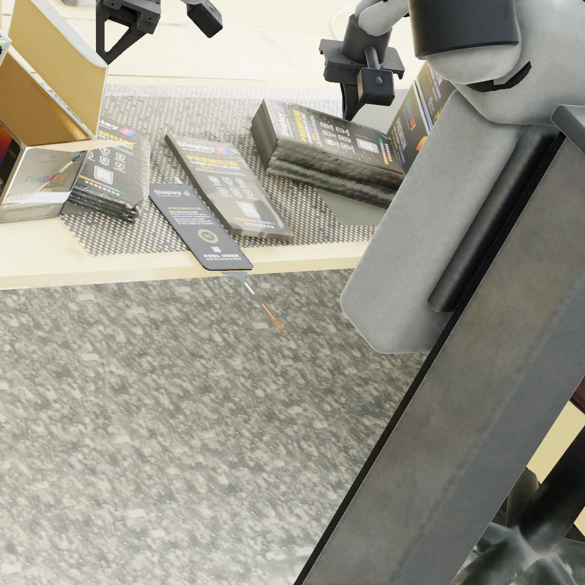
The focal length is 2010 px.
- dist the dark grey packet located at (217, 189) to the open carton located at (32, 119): 0.26 m
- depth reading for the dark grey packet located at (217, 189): 2.37 m
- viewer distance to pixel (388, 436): 2.07 m
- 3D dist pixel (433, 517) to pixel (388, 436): 0.10 m
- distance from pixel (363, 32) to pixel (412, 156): 0.17 m
